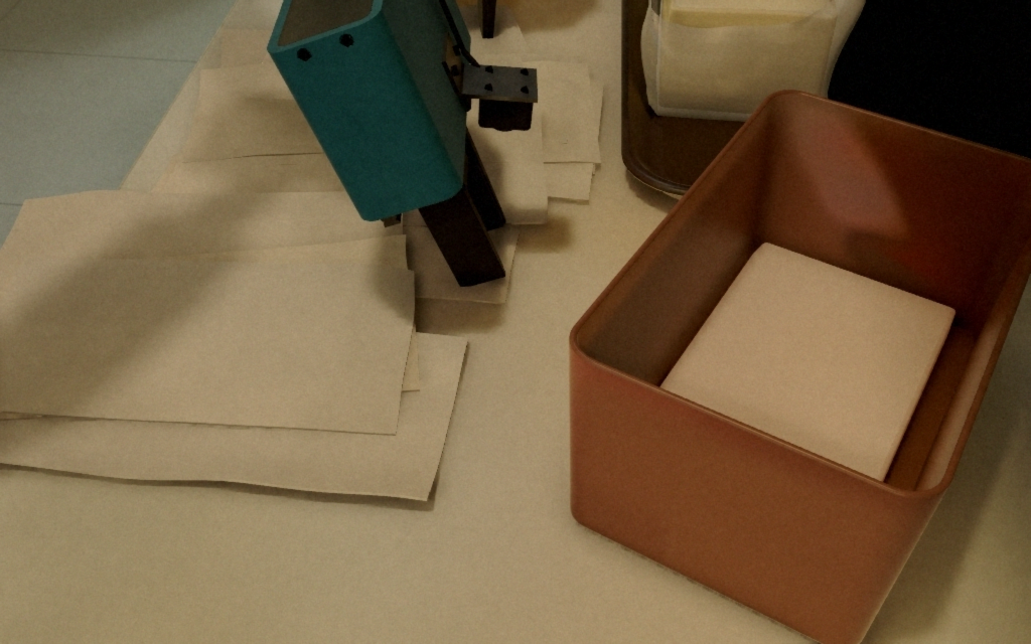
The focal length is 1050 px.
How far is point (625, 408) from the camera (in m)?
0.357
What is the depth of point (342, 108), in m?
0.401
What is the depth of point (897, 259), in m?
0.504
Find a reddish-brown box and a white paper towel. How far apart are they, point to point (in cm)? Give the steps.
Reddish-brown box: pixel (974, 209), depth ~ 47.1 cm
White paper towel: pixel (320, 467), depth ~ 43.7 cm
Difference across the image ~ 30.7 cm
Depth difference = 47.1 - 43.7 = 3.4 cm
Total distance = sqrt(difference across the image**2 + depth difference**2) = sqrt(30.7**2 + 3.4**2) = 30.9 cm
